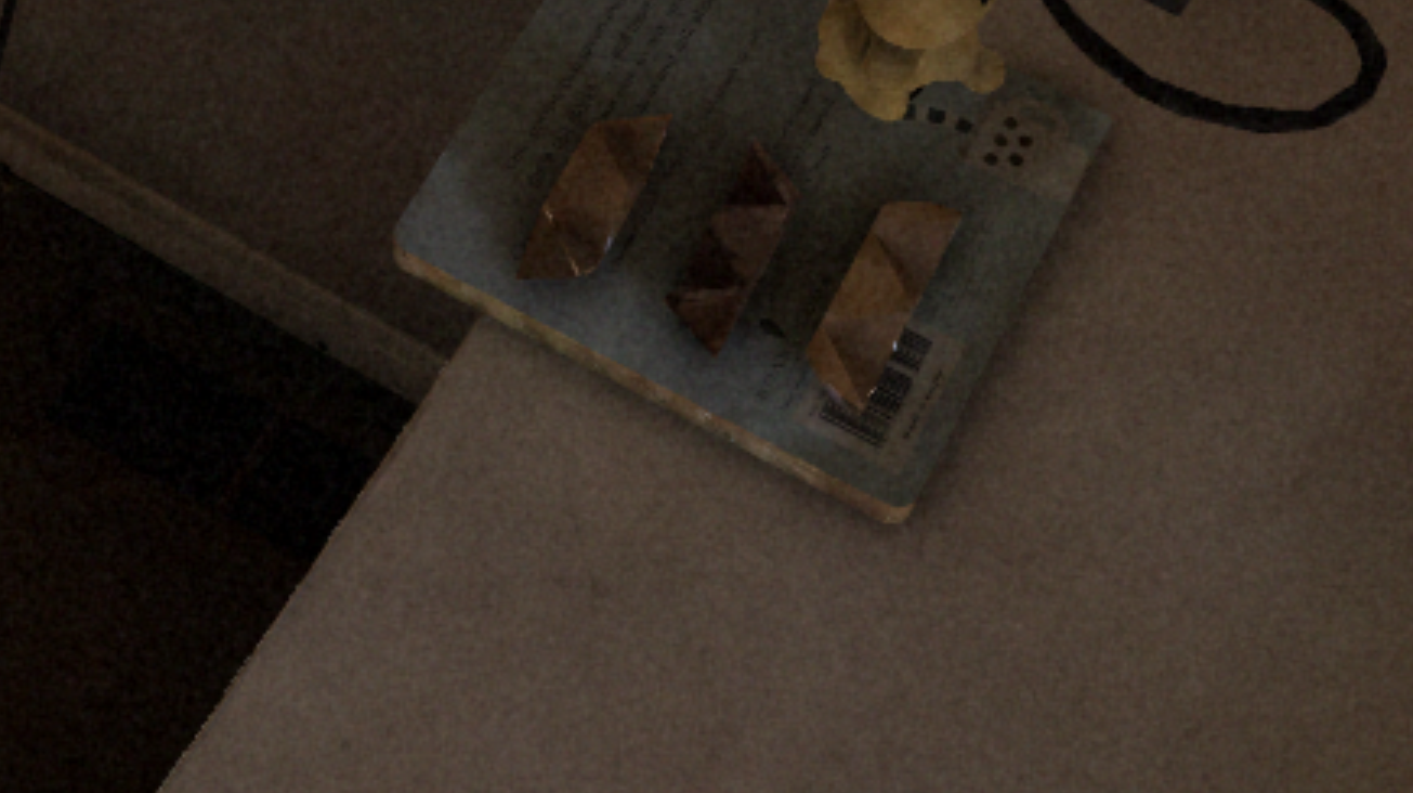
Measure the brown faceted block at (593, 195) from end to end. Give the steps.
Physical size ≈ 5.9 cm
Edge pixels: (546, 278), (638, 117)
Size in pixels = sqrt((638 - 546)^2 + (278 - 117)^2) = 185 px
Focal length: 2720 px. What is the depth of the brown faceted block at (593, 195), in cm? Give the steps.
Depth = focal length * physical size / size in pixels = 2720 * 5.9 / 185 = 86.7 cm
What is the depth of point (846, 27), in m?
0.778
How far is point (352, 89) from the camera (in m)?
1.700
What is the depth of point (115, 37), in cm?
181.0
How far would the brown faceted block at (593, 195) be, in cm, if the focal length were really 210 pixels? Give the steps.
Depth = focal length * physical size / size in pixels = 210 * 5.9 / 185 = 6.7 cm
